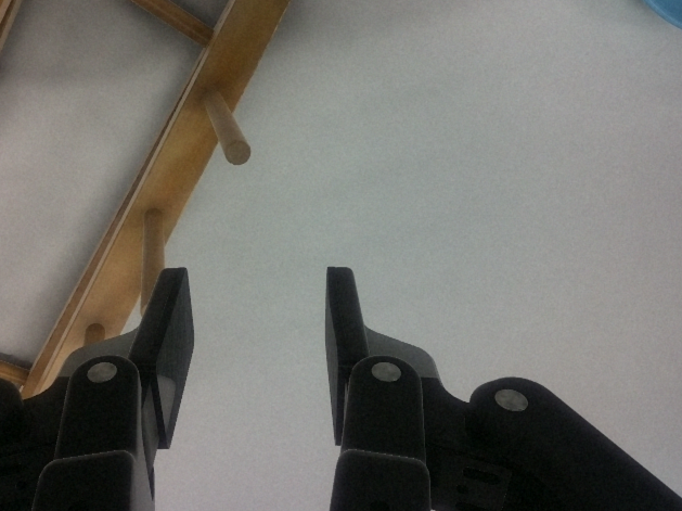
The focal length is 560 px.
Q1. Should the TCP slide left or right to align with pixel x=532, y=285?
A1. Pretty sure it's right.

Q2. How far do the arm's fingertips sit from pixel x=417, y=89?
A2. Approximately 199 mm.

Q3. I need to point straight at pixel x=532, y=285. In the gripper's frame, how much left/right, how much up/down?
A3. To center pixel x=532, y=285 on the tool axis, the gripper moves 172 mm to the right and 114 mm down.

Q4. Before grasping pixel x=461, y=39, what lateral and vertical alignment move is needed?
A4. Just 98 mm to the right and 41 mm up.

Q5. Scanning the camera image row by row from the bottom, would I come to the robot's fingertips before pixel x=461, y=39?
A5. Yes.

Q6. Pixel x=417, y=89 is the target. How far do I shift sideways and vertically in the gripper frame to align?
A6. In gripper coordinates, pointing the fingers straight at pixel x=417, y=89 calls for a shift of 78 mm to the right and 16 mm up.

